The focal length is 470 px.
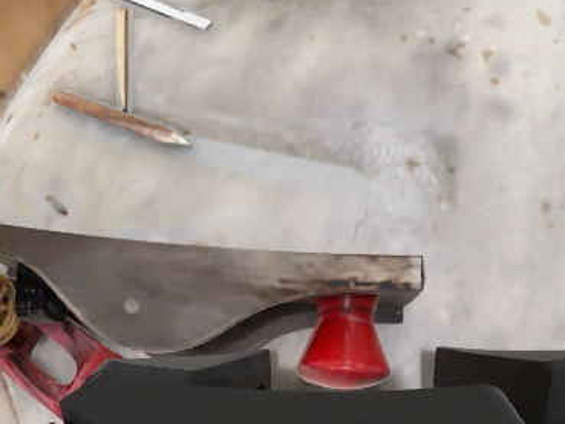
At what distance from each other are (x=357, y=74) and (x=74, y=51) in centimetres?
17.5

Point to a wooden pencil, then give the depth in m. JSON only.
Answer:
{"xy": [97, 110], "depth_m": 0.226}

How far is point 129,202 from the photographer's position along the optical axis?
20.9cm

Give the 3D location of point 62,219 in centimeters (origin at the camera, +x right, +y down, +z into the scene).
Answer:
(-10.6, 0.6, 20.9)

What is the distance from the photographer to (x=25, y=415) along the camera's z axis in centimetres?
17.0

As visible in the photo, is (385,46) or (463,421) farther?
(385,46)

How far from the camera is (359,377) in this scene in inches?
5.20

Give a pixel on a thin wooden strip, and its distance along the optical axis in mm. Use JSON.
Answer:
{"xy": [124, 60], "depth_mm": 247}

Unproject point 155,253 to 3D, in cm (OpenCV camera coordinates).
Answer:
(-4.0, 1.3, 14.3)

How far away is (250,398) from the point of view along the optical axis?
0.07m

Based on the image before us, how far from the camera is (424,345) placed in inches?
6.63

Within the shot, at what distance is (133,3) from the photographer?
0.27 metres

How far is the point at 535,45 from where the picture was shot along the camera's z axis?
0.23 meters

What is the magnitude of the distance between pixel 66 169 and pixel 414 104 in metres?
0.18

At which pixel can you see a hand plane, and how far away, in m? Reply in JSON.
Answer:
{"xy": [213, 280], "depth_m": 0.137}

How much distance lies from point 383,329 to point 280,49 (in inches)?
6.07

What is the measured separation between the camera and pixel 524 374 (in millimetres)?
77

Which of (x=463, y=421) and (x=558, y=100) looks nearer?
(x=463, y=421)

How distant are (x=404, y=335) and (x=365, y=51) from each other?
14.8cm
